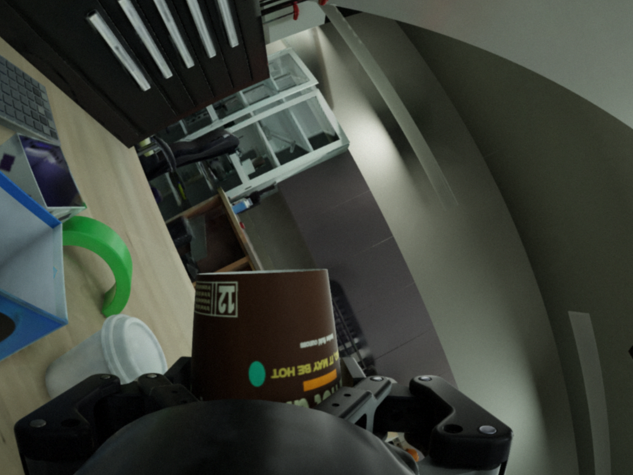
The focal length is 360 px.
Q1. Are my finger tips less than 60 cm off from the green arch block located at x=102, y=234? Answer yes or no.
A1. Yes

